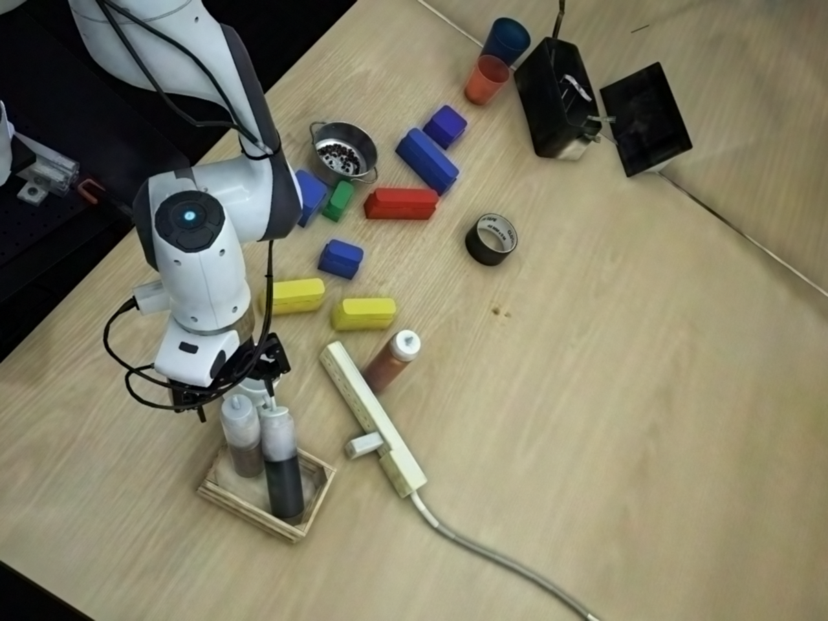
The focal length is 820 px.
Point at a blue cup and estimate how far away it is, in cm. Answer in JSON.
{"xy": [501, 35], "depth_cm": 173.7}
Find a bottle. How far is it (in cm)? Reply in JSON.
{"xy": [239, 443], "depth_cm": 110.4}
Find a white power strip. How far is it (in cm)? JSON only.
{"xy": [366, 401], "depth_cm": 126.8}
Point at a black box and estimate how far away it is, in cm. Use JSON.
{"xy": [558, 92], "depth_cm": 167.6}
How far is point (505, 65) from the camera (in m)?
1.692
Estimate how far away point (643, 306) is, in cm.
165.2
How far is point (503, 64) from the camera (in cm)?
169.4
